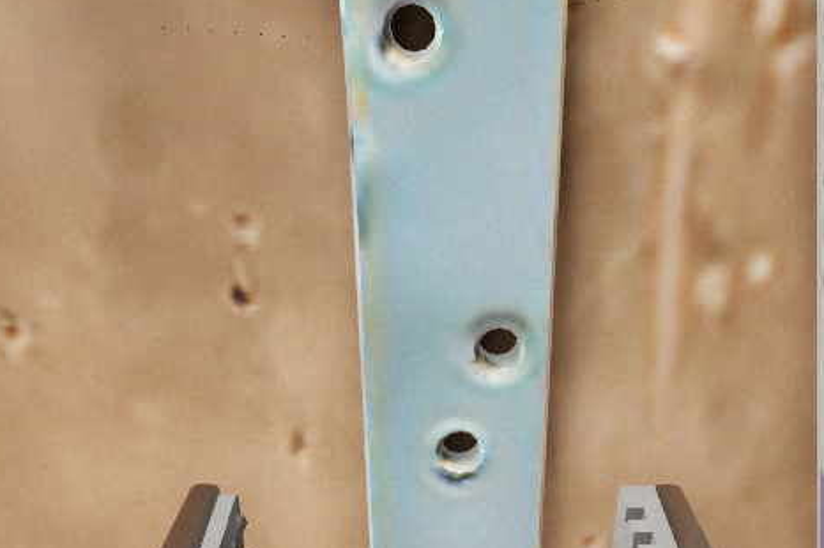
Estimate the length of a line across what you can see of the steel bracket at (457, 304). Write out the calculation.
Real size ~ 2.6 cm
Endpoints: (357, 304), (553, 304)
Size in the image = 553 - 357 = 196 px
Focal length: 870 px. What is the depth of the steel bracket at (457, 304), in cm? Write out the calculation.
Distance = focal length * real size / size in the image = 870 * 2.6 / 196 = 11.5 cm
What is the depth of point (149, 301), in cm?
12.1
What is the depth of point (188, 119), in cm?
11.1
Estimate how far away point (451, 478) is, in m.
0.127
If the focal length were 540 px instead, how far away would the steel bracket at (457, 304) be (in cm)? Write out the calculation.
Distance = focal length * real size / size in the image = 540 * 2.6 / 196 = 7.2 cm
